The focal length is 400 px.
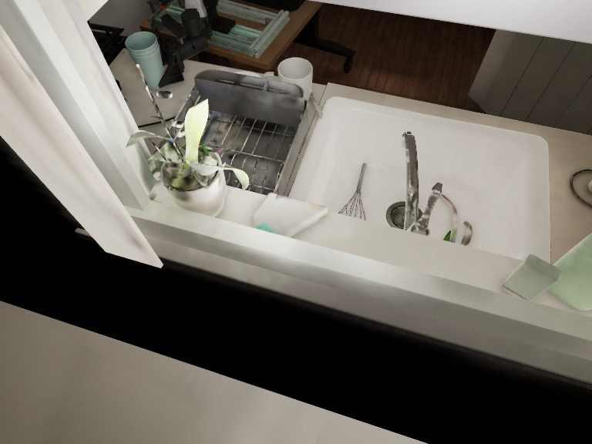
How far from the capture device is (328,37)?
9.498 feet

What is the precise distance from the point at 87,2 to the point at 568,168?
3.813 ft

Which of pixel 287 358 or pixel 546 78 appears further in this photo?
pixel 546 78

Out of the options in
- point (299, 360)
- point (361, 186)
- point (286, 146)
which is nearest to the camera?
point (299, 360)

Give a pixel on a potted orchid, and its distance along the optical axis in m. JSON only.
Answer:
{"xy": [201, 166], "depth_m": 0.531}

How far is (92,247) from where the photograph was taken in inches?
29.67

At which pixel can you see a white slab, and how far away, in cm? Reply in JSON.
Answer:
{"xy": [266, 219], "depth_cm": 66.4}

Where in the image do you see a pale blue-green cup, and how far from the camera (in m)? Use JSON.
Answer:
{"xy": [154, 61], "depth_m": 1.170}

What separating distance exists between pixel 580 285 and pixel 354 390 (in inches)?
28.07

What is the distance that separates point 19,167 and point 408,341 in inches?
24.98

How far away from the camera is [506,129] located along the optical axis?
3.763ft

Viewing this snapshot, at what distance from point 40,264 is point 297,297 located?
0.74 metres

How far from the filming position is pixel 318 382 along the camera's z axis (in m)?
1.18

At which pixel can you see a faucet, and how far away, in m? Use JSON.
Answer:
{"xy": [425, 230], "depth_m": 0.810}

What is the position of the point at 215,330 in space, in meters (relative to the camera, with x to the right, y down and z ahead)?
(-0.205, 0.276, 1.019)

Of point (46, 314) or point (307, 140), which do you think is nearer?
point (307, 140)

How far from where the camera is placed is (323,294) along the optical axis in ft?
2.02

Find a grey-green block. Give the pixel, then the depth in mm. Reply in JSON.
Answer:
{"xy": [534, 270], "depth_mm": 538}

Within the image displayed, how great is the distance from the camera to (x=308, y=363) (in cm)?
101.1

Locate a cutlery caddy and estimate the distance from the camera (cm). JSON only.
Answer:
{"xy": [270, 104], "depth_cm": 104.3}

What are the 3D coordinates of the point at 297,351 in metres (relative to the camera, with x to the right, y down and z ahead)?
(0.005, 0.307, 0.945)

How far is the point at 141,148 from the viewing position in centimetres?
66.4

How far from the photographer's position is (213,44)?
1.58 m
